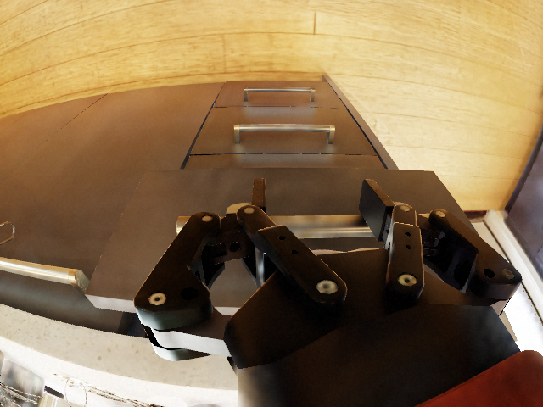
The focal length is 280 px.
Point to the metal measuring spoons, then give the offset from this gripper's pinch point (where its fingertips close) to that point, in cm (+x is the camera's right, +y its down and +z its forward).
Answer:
(102,394), offset (-22.2, 22.9, 5.6)

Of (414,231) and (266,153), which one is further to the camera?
(266,153)

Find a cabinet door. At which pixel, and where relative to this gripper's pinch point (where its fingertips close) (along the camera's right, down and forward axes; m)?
(25, 131), offset (-0.765, -0.207, 0.422)

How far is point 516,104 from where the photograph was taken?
2.911 ft

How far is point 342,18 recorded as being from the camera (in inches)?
29.56

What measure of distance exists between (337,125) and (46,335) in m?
0.565

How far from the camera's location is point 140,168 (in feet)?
1.332

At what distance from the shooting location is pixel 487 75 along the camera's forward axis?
824mm

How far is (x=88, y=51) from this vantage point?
768mm

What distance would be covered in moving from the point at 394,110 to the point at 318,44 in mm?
387

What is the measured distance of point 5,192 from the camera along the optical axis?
35.8cm

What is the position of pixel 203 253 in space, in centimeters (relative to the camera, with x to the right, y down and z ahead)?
(-3.1, 2.2, 12.2)

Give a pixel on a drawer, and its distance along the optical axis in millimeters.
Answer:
[321,125], 453 millimeters

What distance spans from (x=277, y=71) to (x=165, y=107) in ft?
1.402

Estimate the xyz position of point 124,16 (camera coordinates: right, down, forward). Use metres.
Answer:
(-0.498, -0.633, 0.709)

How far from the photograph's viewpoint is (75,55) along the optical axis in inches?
30.22

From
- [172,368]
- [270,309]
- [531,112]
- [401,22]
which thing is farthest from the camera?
[531,112]

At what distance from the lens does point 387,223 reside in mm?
133

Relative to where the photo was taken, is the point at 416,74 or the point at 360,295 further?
the point at 416,74

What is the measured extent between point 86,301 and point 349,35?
969mm
